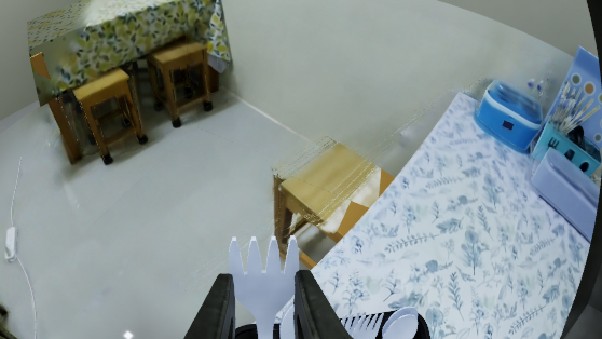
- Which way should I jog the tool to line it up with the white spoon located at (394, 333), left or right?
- right
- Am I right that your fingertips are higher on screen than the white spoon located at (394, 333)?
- yes
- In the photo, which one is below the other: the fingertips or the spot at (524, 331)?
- the spot at (524, 331)
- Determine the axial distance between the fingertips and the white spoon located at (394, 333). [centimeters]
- approximately 4.1 centimeters
